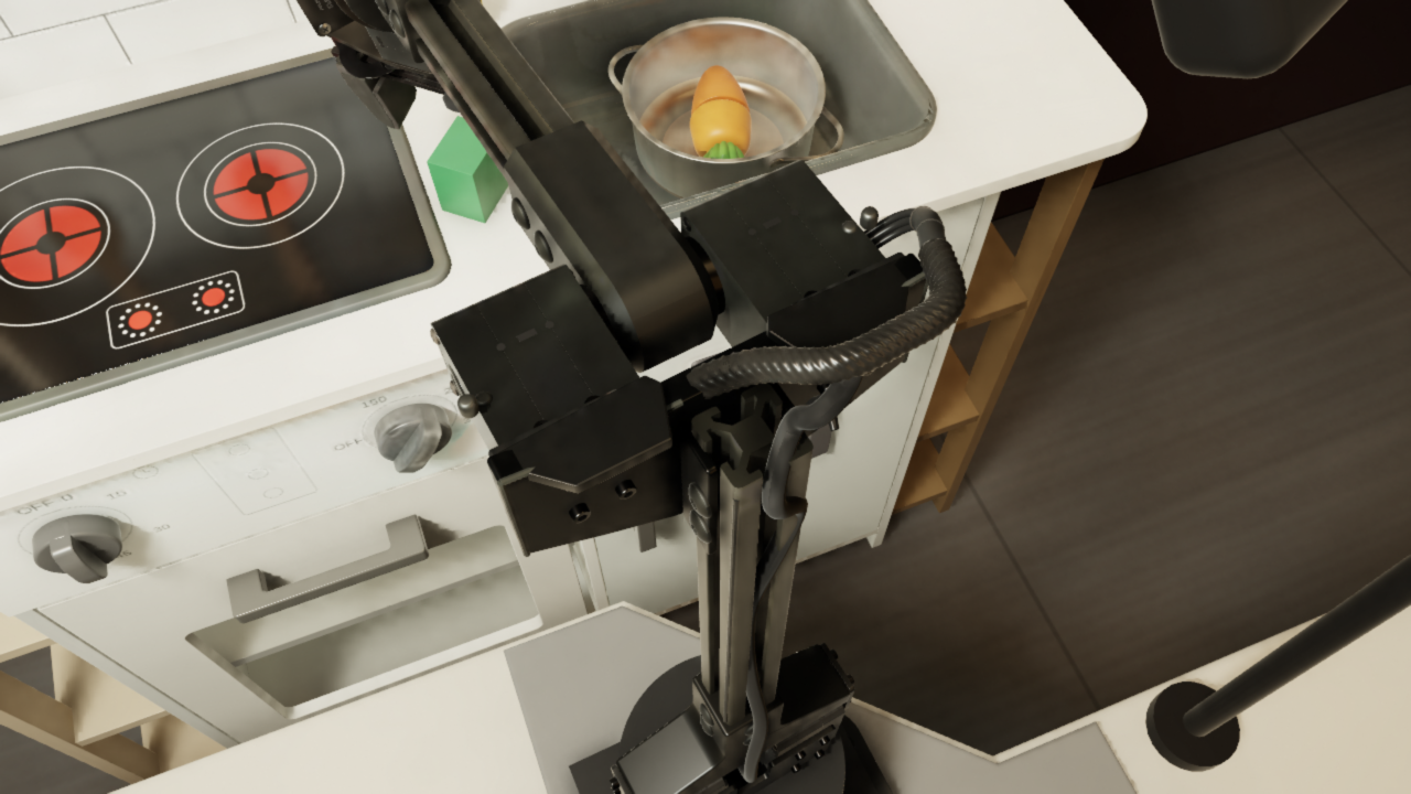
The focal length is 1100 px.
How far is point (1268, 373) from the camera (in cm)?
120.2
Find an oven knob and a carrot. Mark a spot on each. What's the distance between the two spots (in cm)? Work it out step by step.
Oven knob: pixel (409, 453), depth ≈ 59.8 cm
Carrot: pixel (710, 84), depth ≈ 68.3 cm
Offset in the image plane ≈ 27.8 cm
Depth offset = 68.3 − 59.8 = 8.5 cm
Distance = √(offset in the image plane² + depth offset²) = √(27.8² + 8.5²) = 29.1 cm
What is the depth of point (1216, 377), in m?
1.199
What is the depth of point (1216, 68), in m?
0.200
